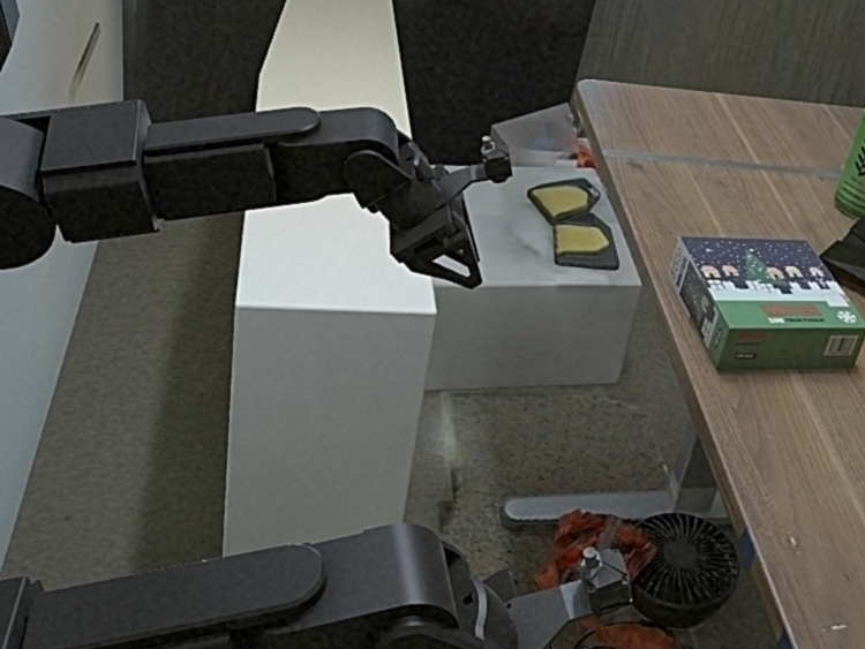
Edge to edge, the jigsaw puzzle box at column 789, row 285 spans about 0.18m.
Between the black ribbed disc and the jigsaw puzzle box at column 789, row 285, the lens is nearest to the jigsaw puzzle box.
